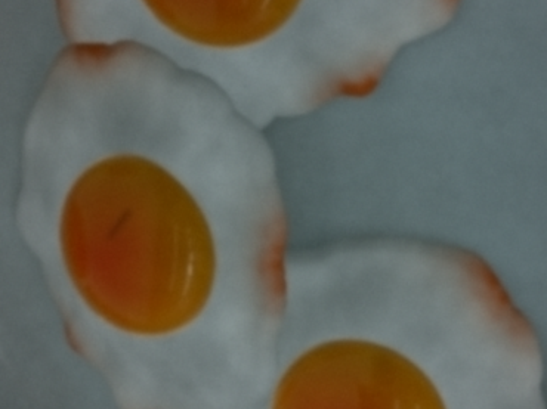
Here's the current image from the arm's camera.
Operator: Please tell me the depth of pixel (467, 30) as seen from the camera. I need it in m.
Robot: The depth is 0.219m.
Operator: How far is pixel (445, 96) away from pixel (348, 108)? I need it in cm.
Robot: Around 2.0cm.
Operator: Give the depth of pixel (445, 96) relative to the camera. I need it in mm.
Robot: Looks like 224mm.
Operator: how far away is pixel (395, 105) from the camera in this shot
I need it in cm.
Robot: Its depth is about 22.9cm.
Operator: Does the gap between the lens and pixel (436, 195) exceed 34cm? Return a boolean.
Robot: false
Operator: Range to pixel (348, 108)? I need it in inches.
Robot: Somewhere near 9.2in.
